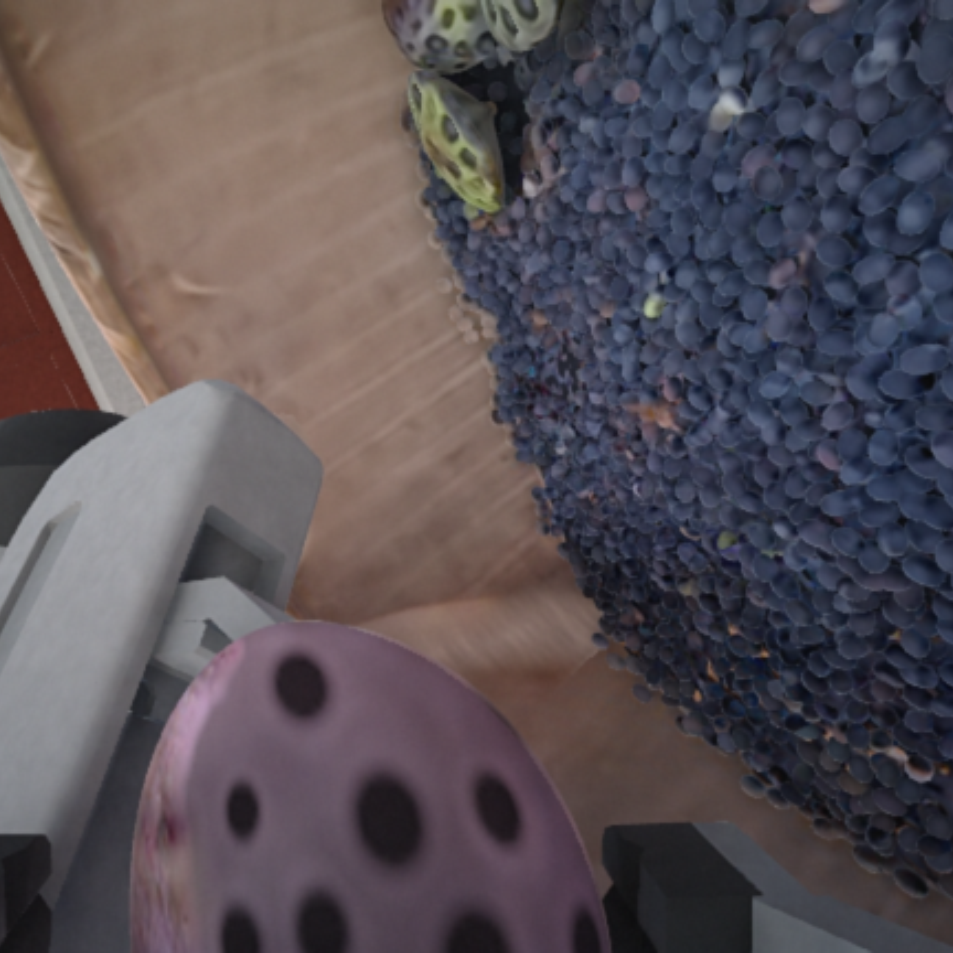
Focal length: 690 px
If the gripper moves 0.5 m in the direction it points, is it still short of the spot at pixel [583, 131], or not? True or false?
False
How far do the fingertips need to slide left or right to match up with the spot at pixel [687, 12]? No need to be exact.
0.15 m right
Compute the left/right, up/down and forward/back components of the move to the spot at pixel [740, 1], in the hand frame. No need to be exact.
0.17 m right, then 0.25 m up, then 0.20 m forward
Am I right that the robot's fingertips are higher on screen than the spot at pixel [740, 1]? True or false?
False
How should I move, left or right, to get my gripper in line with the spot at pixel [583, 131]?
Right
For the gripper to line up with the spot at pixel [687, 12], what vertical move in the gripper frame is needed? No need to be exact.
0.26 m up
